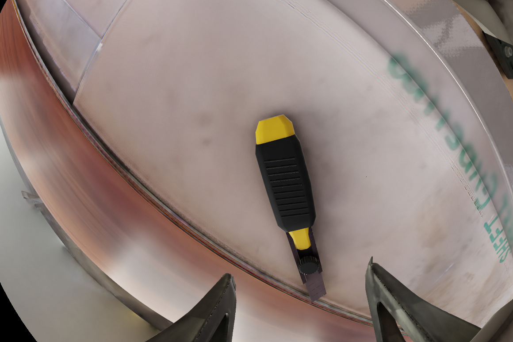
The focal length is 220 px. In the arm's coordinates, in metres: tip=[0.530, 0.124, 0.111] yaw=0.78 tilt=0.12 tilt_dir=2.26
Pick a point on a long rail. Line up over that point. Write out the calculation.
Long rail: pixel (467, 81)
Spot straight below the gripper: (295, 212)
Error right in the image ≈ 0.124 m
Error up in the image ≈ 0.097 m
Image right, in the arm's axes = (cos(yaw), sin(yaw)) = (cos(0.78), sin(0.78)) = (0.711, 0.703)
Image up, in the arm's axes = (-sin(yaw), cos(yaw)) = (-0.703, 0.711)
Move = error right × image right + error up × image up = 0.124 × (0.711, 0.703) + 0.097 × (-0.703, 0.711) = (0.020, 0.156) m
Target = tip + move = (0.530, 0.124) + (0.020, 0.156) = (0.550, 0.280) m
Length of the move = √(0.020² + 0.156²) = 0.157 m
Lined up before moving (within 0.02 m)? 0.157 ≥ 0.02, so no
